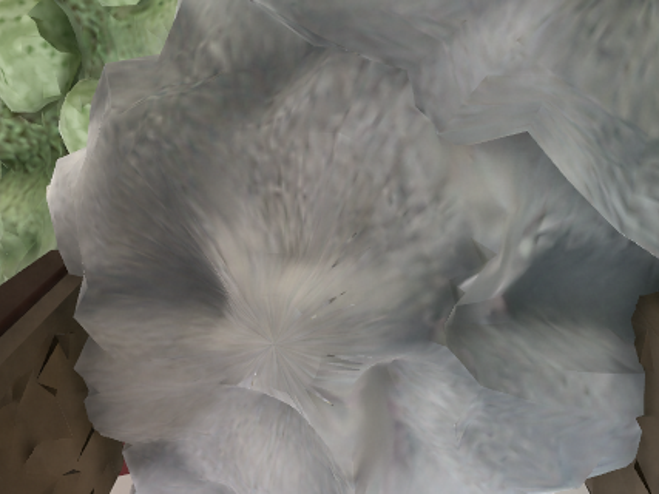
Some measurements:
If I'm looking through this camera, how far away is the point at 122,374? Answer in inches. Reply in plain English.
That's 2.3 inches.

i need the depth for the point at 652,20
Answer in inches. Reply in plain English.
About 1.5 inches from the camera.

What depth does the camera see the point at 337,483 at? Answer in inches. Reply in plain English.
Close to 2.2 inches.

What's the distance from my viewpoint to the point at 383,392? Answer in inches. Reply in plain English.
I'd estimate 2.2 inches.

